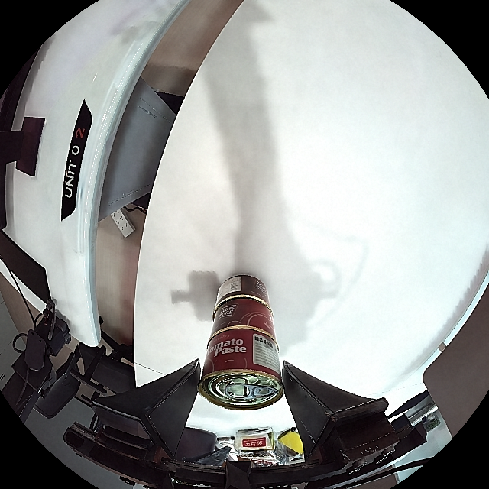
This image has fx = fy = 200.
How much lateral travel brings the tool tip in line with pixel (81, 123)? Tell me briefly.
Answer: Something like 17 centimetres to the left.
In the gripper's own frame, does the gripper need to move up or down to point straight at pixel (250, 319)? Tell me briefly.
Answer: You'd move up.
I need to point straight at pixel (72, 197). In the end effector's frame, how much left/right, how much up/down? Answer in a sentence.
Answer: Move the gripper 20 centimetres to the left and 14 centimetres up.
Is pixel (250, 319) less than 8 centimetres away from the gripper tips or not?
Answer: Yes.
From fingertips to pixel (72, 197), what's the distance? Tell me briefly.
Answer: Around 25 centimetres, I'd say.
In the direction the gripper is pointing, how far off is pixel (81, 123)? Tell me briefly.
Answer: 3 centimetres ahead.
